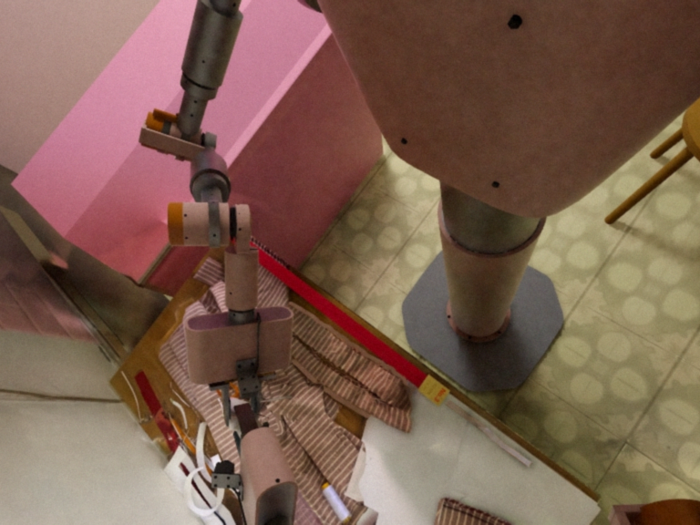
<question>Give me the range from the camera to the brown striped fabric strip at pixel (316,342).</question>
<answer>29.4 inches</answer>
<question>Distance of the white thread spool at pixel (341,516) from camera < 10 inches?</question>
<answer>no</answer>
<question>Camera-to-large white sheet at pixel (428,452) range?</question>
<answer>25.1 inches</answer>
